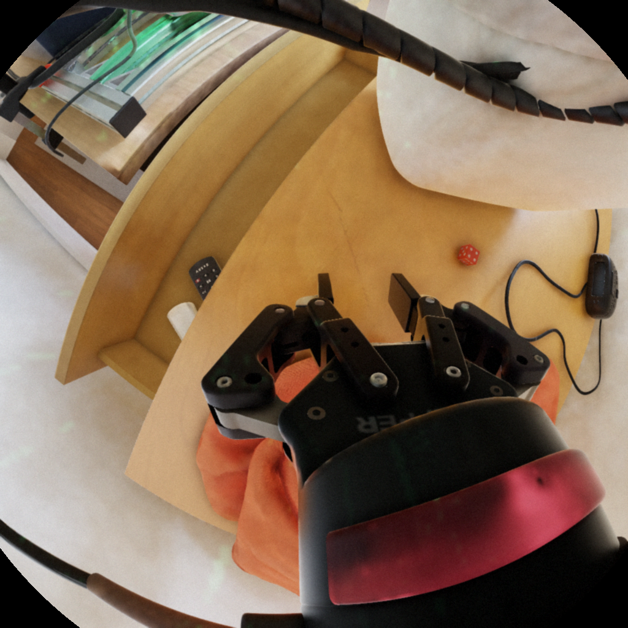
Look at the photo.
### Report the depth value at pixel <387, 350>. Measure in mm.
Depth: 98mm.

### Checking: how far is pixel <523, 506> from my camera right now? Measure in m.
The camera is 0.022m from pixel <523, 506>.

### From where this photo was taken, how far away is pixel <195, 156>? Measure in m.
0.273m from the camera.

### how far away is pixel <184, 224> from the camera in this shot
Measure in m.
0.365m.

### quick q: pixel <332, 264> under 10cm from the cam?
No.

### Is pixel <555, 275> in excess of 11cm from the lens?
Yes.

